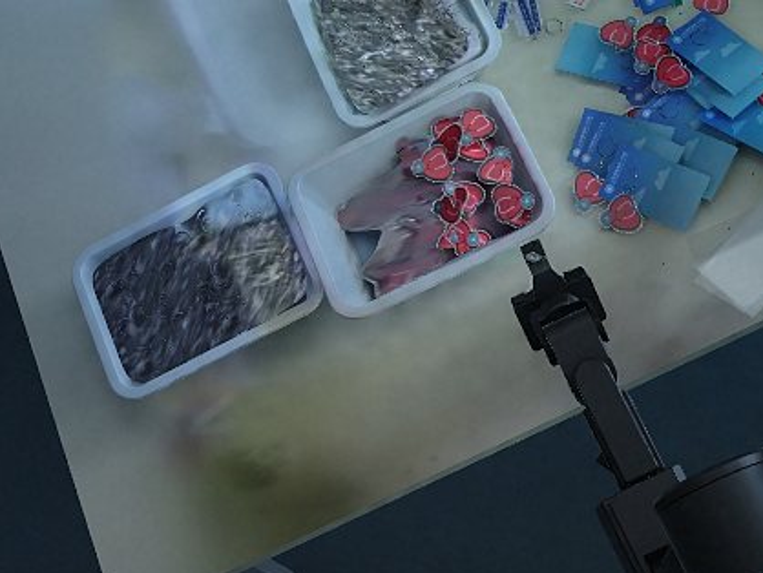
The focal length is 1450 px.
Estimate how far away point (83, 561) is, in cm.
281.8
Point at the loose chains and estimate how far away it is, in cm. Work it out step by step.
Position in the image: (150, 314)
Edges: (107, 329), (288, 232)
Span in the image = √((288 - 107)² + (329 - 232)²) = 205 px
Physical span ≈ 28.9 cm
Distance = focal length × physical span / span in the image = 1450 × 28.9 / 205 = 204.4 cm
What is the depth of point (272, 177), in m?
2.02
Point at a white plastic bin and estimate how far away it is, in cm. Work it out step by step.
Position in the image: (325, 247)
Edges: (310, 254), (529, 145)
Span in the image = √((529 - 310)² + (254 - 145)²) = 245 px
Physical span ≈ 32.9 cm
Distance = focal length × physical span / span in the image = 1450 × 32.9 / 245 = 194.7 cm
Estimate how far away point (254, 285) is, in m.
1.97
